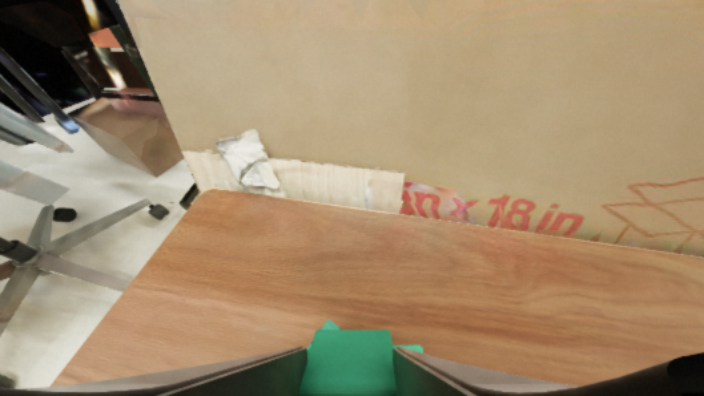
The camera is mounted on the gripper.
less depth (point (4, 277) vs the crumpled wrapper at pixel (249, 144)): crumpled wrapper at pixel (249, 144)
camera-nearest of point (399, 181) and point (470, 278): point (470, 278)
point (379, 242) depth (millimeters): 211
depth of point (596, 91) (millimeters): 152
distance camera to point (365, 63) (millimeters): 174
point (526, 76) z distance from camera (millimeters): 156
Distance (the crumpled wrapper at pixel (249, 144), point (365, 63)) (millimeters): 128
